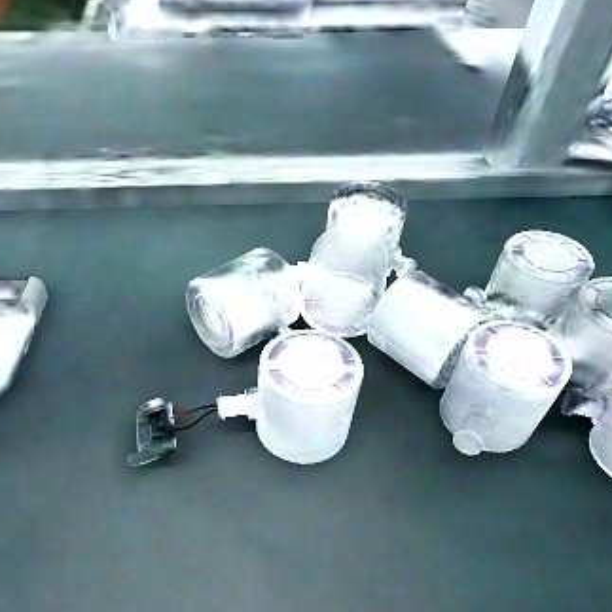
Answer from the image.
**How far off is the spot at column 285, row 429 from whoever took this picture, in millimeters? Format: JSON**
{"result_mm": 284}

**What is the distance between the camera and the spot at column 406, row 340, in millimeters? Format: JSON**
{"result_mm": 337}

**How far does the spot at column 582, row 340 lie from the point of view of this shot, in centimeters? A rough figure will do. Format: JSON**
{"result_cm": 35}

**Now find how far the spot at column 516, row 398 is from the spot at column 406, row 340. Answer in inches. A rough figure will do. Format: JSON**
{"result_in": 3}

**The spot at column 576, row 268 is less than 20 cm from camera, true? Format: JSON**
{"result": false}

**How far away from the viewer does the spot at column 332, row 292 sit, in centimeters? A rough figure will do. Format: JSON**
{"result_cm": 36}

